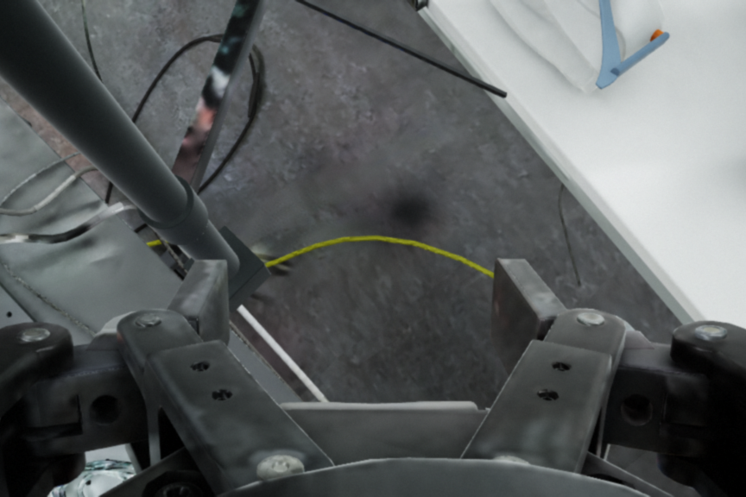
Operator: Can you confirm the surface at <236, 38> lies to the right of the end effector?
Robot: no
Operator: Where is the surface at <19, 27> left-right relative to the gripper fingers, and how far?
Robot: 124mm to the left
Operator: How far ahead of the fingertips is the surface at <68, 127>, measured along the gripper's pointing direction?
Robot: 182mm
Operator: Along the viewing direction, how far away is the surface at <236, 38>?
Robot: 561mm
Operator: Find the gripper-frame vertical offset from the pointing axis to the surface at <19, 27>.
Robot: 62mm up
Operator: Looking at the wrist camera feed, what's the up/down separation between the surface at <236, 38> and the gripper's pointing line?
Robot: 52mm up
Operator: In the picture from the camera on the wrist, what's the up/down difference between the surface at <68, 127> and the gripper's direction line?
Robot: 16mm up
